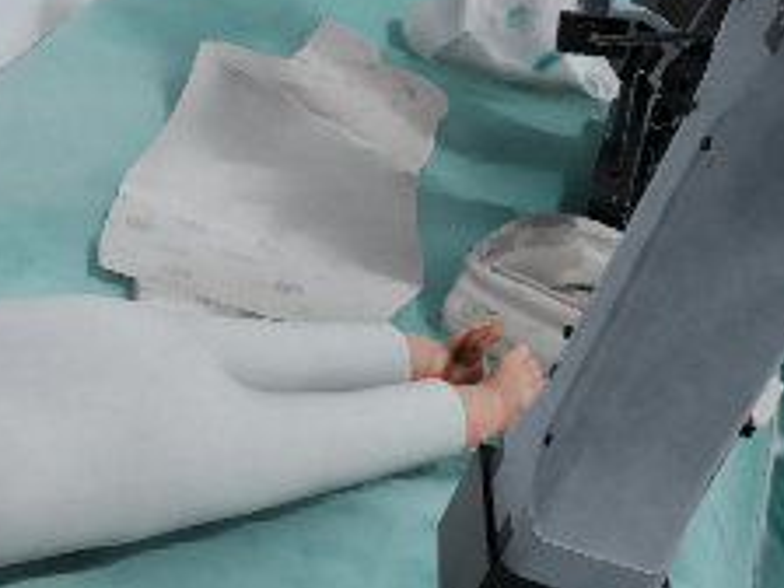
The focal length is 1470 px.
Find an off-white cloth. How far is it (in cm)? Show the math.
Location: (285, 180)
Opposite edges: (144, 150), (419, 188)
Size in the image = √((419 - 144)² + (188 - 150)²) = 278 px
Physical size ≈ 19.8 cm
Depth = focal length × physical size / size in the image = 1470 × 19.8 / 278 = 104.7 cm
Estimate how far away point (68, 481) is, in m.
0.624
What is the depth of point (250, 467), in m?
0.676
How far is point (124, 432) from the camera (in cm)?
63.9
